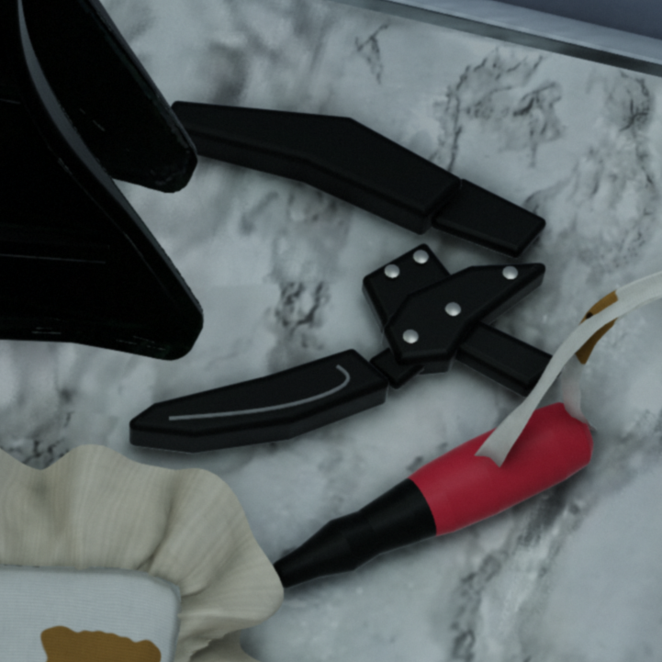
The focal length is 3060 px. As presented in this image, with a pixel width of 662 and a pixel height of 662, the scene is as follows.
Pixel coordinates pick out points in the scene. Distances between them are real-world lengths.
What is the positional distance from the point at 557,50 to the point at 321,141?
0.384ft

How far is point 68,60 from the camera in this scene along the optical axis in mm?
804

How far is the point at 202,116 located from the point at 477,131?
10.0 centimetres

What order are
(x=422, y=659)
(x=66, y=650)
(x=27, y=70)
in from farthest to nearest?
(x=422, y=659) → (x=66, y=650) → (x=27, y=70)

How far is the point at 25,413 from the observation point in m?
1.025

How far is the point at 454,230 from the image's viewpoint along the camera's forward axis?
105.6 centimetres

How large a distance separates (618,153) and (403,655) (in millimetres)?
209

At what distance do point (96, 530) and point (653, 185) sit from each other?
0.835 ft

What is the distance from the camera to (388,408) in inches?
40.71

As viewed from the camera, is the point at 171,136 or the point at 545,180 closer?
the point at 171,136

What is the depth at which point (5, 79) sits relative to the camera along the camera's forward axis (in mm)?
687

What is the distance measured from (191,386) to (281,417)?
0.130ft

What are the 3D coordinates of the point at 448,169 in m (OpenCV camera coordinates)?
(0.041, -0.057, 1.080)

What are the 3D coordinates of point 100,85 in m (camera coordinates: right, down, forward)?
(-0.061, -0.064, 0.808)

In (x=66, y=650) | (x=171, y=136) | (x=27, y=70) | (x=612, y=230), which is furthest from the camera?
(x=612, y=230)

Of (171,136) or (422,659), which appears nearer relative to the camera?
(171,136)

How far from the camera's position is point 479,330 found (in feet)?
3.395

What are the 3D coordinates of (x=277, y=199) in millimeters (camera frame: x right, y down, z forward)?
(-19, -46, 1070)

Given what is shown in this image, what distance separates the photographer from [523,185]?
107.9cm

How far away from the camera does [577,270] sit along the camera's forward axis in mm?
1064

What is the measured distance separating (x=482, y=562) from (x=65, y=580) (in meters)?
0.147

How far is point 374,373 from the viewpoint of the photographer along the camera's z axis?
3.346 feet
